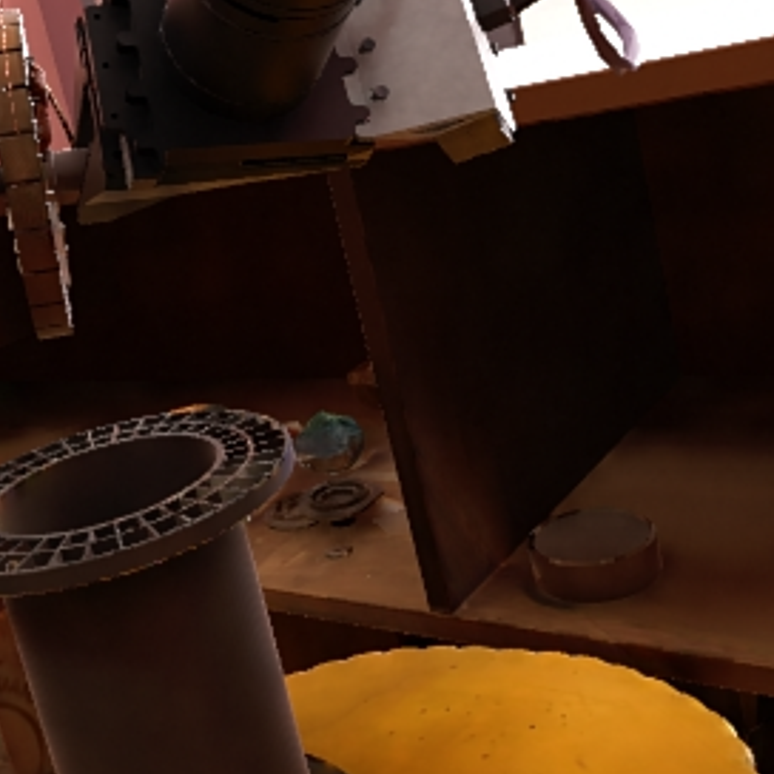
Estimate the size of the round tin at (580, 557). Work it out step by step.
Physical size ≈ 8.0 cm
Edge pixels: (532, 567), (657, 542)
Size in the image = √((657 − 532)² + (567 − 542)²) = 127 px
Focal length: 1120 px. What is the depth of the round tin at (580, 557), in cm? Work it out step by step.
Depth = focal length × physical size / size in the image = 1120 × 8.0 / 127 = 70.6 cm
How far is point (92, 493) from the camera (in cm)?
51.6
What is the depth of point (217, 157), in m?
0.375
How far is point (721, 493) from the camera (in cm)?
81.0
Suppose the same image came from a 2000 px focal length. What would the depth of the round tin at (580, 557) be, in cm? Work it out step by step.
Depth = focal length × physical size / size in the image = 2000 × 8.0 / 127 = 126.0 cm
